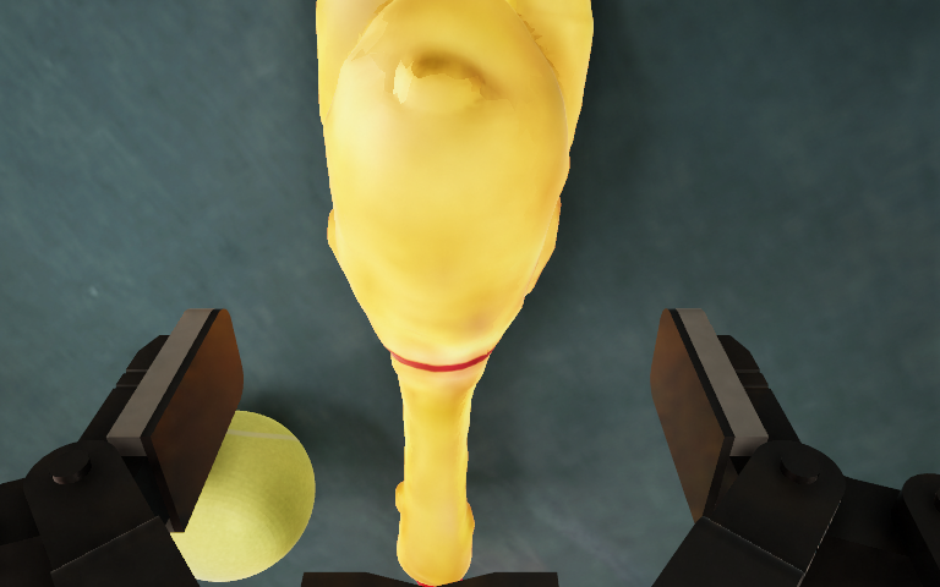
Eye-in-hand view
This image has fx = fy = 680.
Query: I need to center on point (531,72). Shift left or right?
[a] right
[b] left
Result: a
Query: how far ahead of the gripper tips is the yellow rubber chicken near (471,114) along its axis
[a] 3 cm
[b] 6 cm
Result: a
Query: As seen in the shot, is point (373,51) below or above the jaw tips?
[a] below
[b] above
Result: b
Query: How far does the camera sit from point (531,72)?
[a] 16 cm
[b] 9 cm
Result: a
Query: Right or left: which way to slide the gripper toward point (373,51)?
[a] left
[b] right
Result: a
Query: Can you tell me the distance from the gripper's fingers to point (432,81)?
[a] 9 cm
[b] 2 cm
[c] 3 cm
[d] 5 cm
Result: d
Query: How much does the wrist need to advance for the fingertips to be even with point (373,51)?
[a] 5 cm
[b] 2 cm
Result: a
